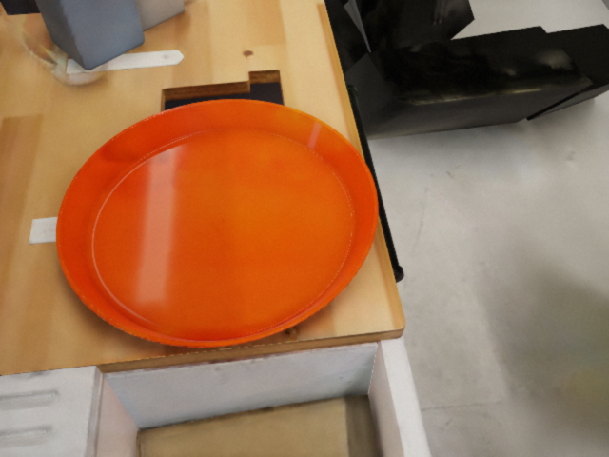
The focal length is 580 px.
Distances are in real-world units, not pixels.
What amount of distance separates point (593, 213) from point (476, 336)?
361mm

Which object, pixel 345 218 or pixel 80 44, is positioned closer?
pixel 345 218

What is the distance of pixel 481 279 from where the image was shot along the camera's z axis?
1.001 meters

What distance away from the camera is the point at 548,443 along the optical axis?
831 mm

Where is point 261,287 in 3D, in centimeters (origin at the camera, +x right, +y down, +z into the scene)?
(-2.4, 3.3, 32.4)

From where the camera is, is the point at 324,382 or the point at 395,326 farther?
the point at 324,382

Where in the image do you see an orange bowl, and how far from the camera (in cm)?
(159, 197), 36.5 cm

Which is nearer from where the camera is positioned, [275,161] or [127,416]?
[127,416]

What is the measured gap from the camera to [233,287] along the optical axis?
324 mm

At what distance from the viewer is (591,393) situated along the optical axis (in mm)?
873

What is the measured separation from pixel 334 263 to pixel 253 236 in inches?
2.01

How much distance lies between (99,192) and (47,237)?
0.134 feet

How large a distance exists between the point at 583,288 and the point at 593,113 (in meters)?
0.460

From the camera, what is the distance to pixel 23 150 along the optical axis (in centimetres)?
39.7

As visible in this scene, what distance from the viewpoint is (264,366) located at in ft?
1.057

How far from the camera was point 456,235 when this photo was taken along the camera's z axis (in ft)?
3.478

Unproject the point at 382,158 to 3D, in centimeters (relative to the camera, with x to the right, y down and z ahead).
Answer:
(15.8, -14.2, 118.4)

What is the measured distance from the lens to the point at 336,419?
36.1cm
